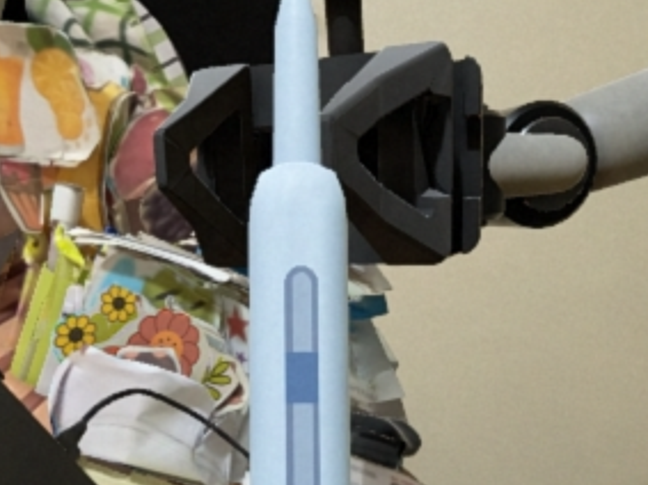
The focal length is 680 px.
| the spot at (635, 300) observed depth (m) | 0.82 |
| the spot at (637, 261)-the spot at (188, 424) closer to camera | spot at (188, 424) |
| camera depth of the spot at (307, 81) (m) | 0.09 |
